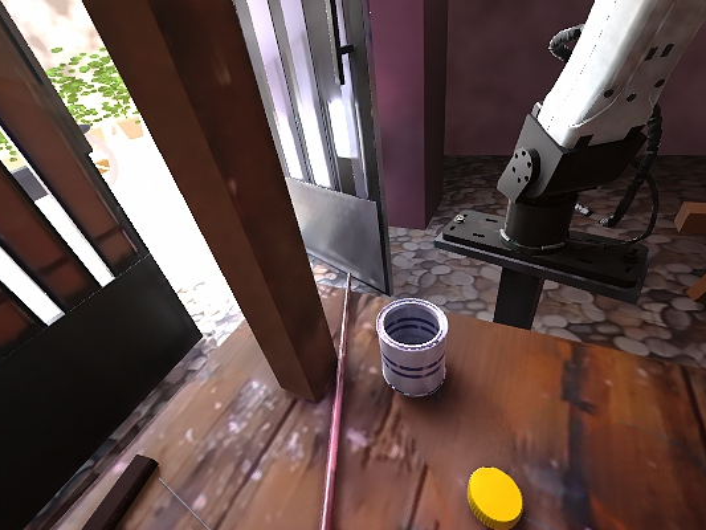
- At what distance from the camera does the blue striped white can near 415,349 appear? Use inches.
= 9.7
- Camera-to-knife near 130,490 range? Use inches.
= 9.2
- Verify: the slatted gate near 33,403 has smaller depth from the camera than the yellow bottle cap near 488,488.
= no
